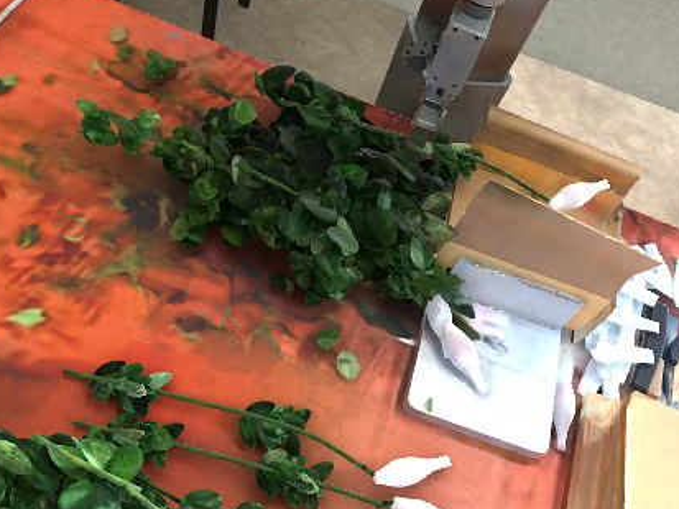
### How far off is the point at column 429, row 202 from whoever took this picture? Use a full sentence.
The z-distance from the camera to the point at column 429, row 202 is 37.6 inches.

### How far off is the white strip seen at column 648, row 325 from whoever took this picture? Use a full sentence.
The z-distance from the camera to the white strip seen at column 648, row 325 is 38.9 inches.

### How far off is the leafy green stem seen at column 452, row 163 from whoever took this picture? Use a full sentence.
The z-distance from the camera to the leafy green stem seen at column 452, row 163 is 37.2 inches.

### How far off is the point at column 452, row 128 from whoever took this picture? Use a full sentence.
The z-distance from the camera to the point at column 452, row 128 is 46.9 inches.

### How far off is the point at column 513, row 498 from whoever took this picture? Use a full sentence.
The z-distance from the camera to the point at column 513, row 498 is 34.1 inches.

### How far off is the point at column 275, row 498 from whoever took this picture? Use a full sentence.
The z-distance from the camera to the point at column 275, row 498 is 31.7 inches.

